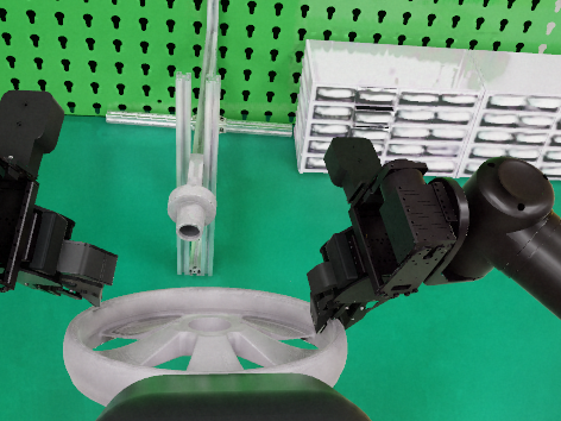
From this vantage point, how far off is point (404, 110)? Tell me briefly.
Looks like 1.45 metres.

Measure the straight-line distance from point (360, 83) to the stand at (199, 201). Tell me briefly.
Straight line: 0.47 metres.

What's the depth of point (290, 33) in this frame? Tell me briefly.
Looks like 1.51 metres.

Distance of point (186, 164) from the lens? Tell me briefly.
It's roughly 1.16 metres from the lens.

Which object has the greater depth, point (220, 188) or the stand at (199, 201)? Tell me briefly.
Point (220, 188) is further.

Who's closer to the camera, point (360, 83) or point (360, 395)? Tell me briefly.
Point (360, 395), it seems.

